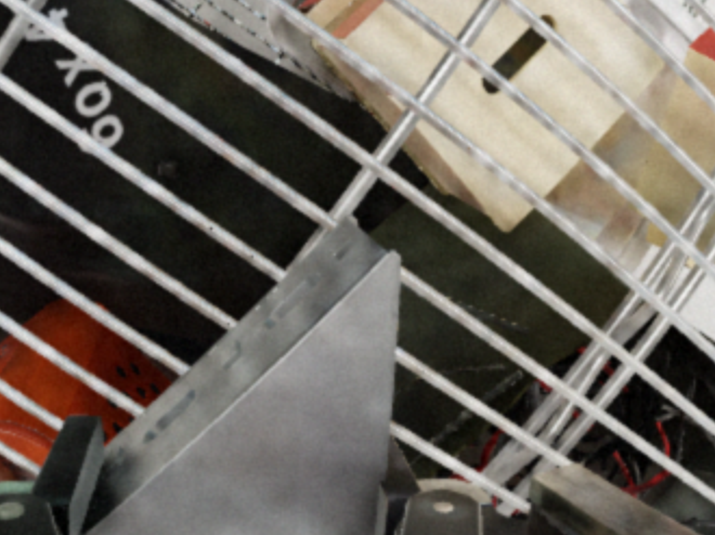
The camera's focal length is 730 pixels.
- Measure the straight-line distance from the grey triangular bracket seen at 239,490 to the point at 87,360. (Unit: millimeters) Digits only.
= 382
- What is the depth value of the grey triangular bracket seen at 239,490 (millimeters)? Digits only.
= 118
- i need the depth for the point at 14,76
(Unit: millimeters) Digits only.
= 422
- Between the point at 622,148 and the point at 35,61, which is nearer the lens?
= point at 35,61
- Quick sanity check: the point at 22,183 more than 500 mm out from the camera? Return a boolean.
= False
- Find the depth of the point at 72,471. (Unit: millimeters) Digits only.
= 116
